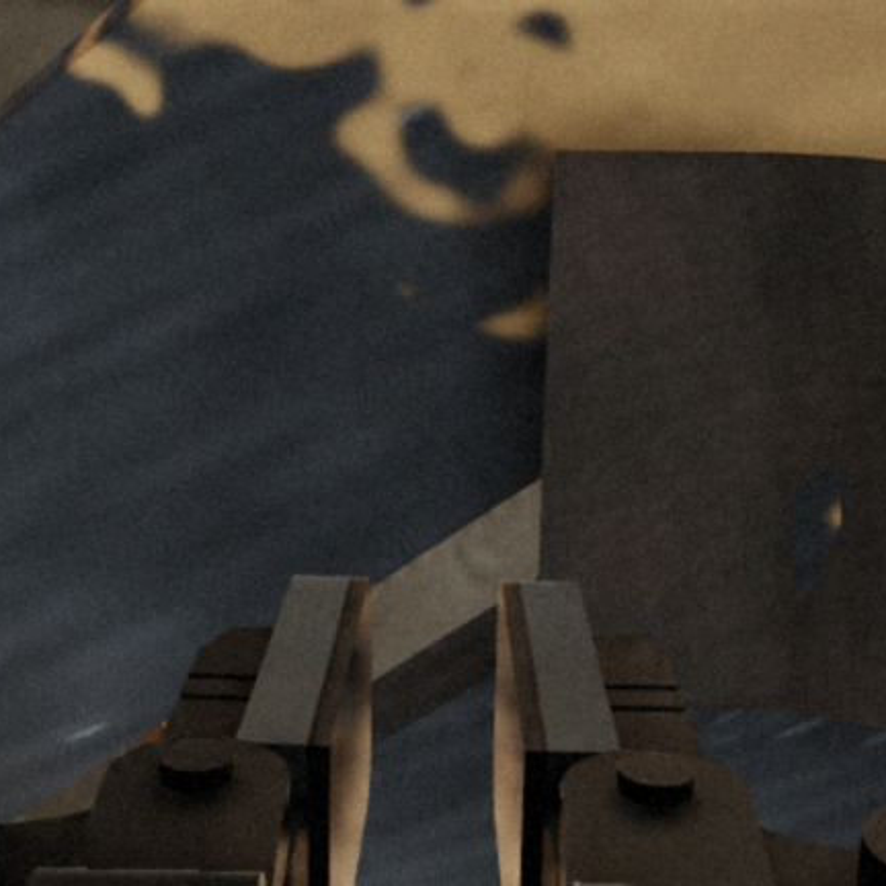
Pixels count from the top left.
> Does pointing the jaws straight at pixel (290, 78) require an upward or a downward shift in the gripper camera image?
up
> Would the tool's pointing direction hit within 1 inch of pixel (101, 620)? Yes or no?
no
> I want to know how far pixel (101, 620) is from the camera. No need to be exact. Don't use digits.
eleven inches
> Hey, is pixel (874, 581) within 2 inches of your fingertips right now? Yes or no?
no
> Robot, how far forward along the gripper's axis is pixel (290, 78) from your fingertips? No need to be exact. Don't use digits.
three inches
